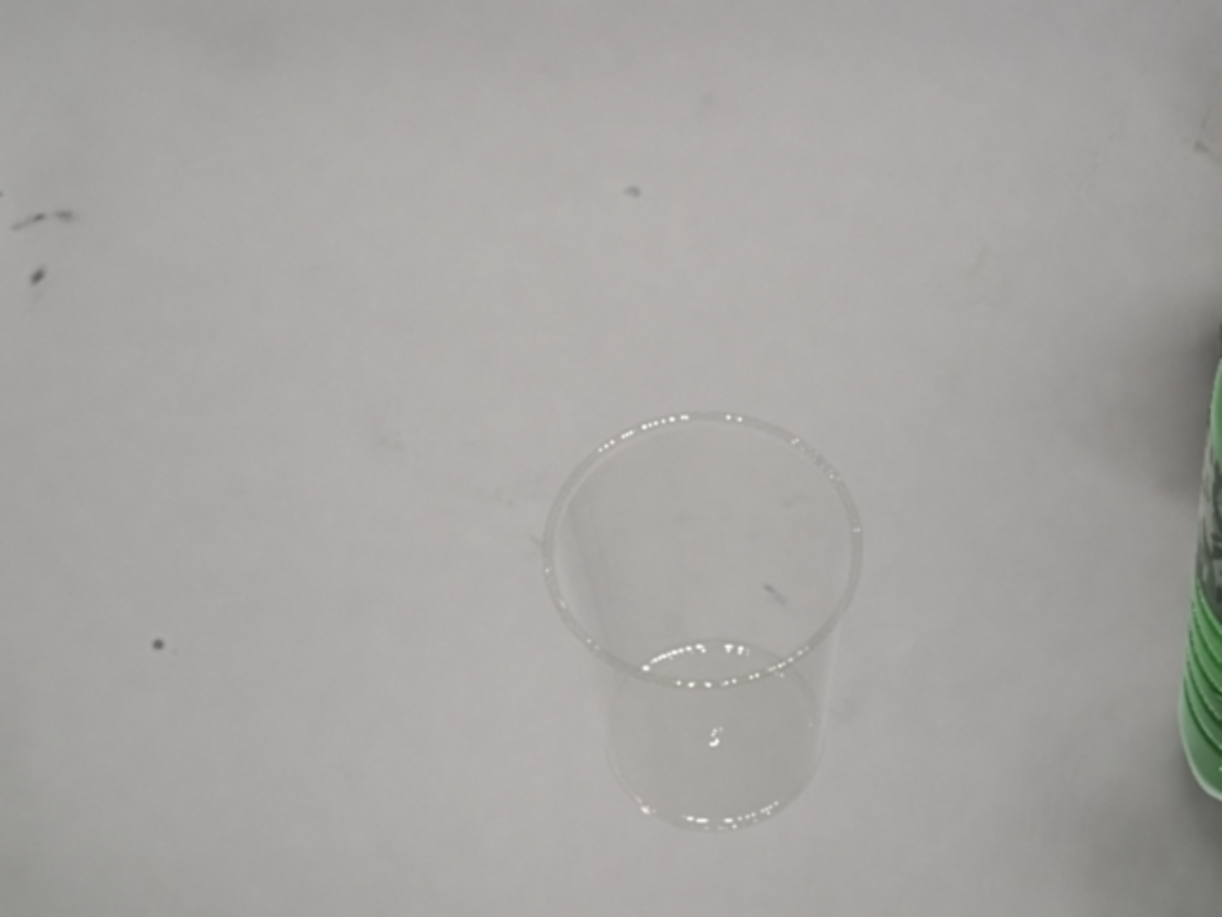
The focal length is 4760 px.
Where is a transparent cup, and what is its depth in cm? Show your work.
Pixel: (757, 598)
Endpoints: (582, 665), (862, 565)
Apparent span = √((862 - 582)² + (665 - 565)²) = 297 px
Real span ≈ 6.9 cm
Depth = focal length · real span / apparent span = 4760 · 6.9 / 297 = 110.6 cm
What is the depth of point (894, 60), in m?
1.27
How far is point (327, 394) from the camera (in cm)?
122.2
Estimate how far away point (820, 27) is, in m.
1.27
